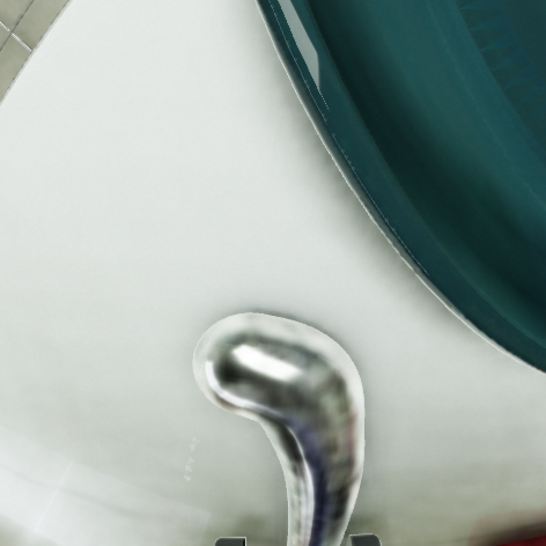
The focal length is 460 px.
Distance of the metal utensil located at (273, 355) from the lens? No need to be exact. Answer in a sentence.
The estimated depth of the metal utensil located at (273, 355) from the camera is 3 inches.
Please identify which of the point at (245, 485) and the point at (89, 235) is nearest the camera. Answer in a sentence.
Of the point at (245, 485) and the point at (89, 235), nearest the camera position is the point at (89, 235).
Estimate the camera's range to the point at (427, 491). No need to be exact. Answer in a sentence.
From where the picture was taken, the point at (427, 491) is about 4 inches away.
The point at (141, 341) is how far from the camera? No need to be exact. Answer in a sentence.
The image puts the point at (141, 341) at a depth of 3 inches.
For the point at (545, 541) and the point at (198, 332), whose distance to the camera is larger? Answer in a sentence.
Of the point at (545, 541) and the point at (198, 332), the one sitting further away is the point at (545, 541).
what depth is the point at (374, 411) at
No need to be exact. Answer in a sentence.
Measured from the camera, the point at (374, 411) is 3 inches away.
